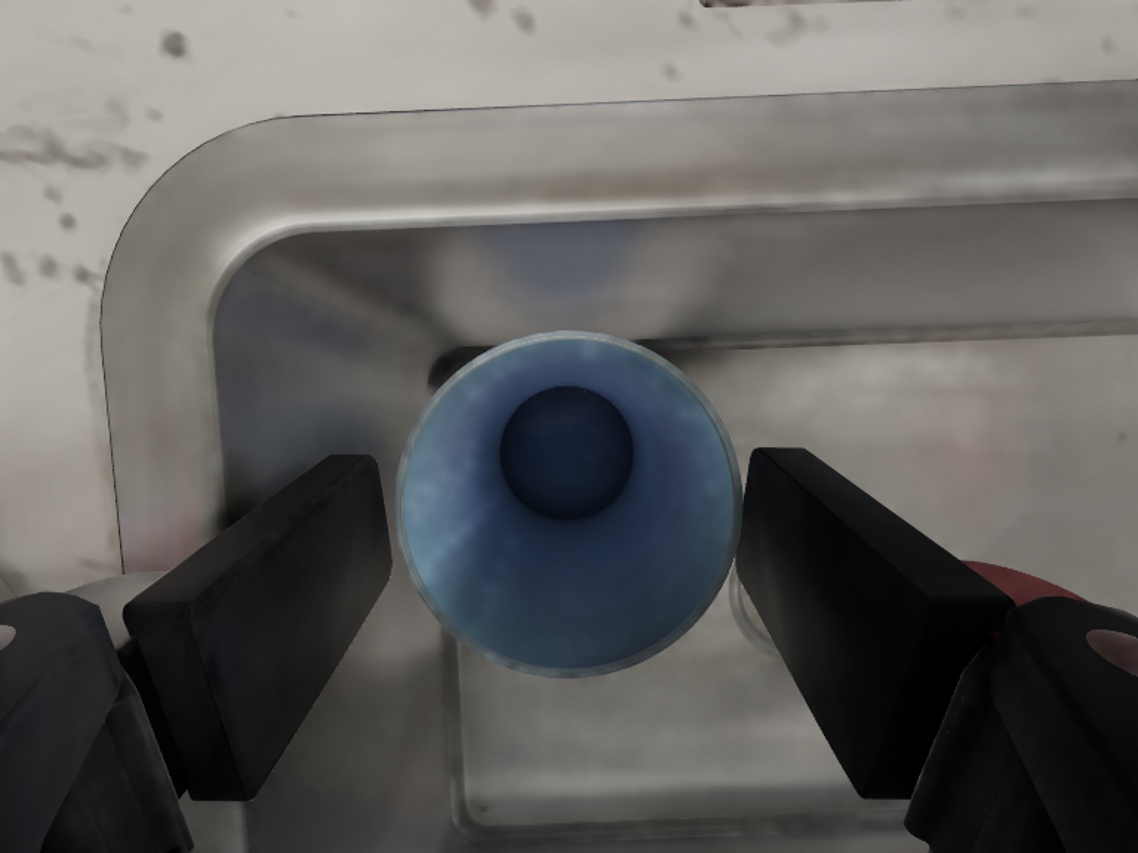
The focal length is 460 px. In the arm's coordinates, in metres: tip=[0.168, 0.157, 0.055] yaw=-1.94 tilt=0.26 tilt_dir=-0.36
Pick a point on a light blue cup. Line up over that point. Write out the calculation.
Light blue cup: pixel (548, 569)
Where the gripper would land: (566, 467)
Gap right in the picture: about -0.003 m
Gap up in the picture: about -0.017 m
Picture right, in the arm's axes = (cos(yaw), sin(yaw)) = (cos(-1.94), sin(-1.94)) = (-0.361, -0.933)
Picture up, in the arm's axes = (-sin(yaw), cos(yaw)) = (0.933, -0.361)
Move = gap right * picture right + gap up * picture up = -0.003 * (-0.361, -0.933) + (-0.017) * (0.933, -0.361) = (-0.015, 0.009) m
New position = tip + move = (0.168, 0.157) + (-0.015, 0.009) = (0.153, 0.166) m
Length of the move = sqrt((-0.015)^2 + 0.009^2) = 0.017 m
Lined up before the move (within 0.02 m)? 0.017 < 0.02, so yes
